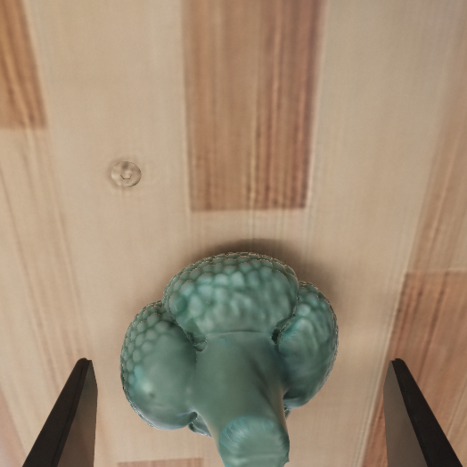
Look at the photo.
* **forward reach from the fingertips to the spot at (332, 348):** 0.006 m
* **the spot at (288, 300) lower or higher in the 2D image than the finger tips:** higher
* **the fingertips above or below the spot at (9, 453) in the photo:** above
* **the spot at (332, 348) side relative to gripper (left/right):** right
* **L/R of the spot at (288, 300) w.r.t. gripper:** right
